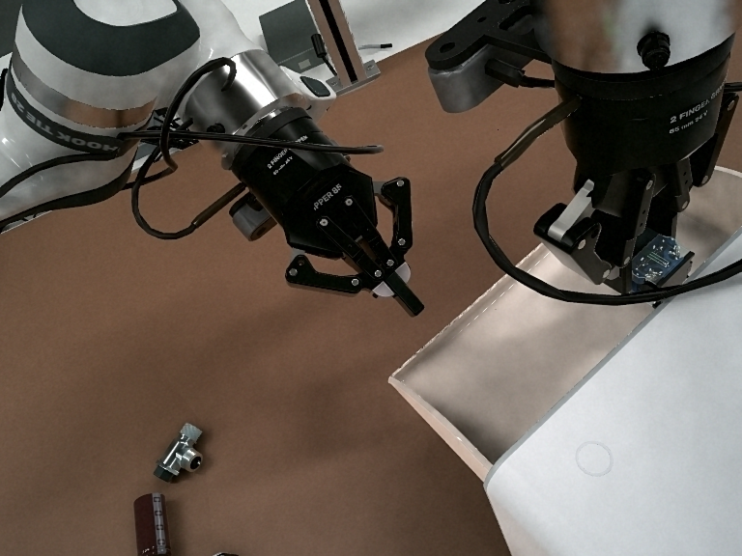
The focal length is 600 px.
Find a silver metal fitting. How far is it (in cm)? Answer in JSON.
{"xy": [180, 458], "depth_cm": 62.0}
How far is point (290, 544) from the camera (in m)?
0.559
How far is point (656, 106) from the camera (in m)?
0.260
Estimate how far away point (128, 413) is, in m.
0.701
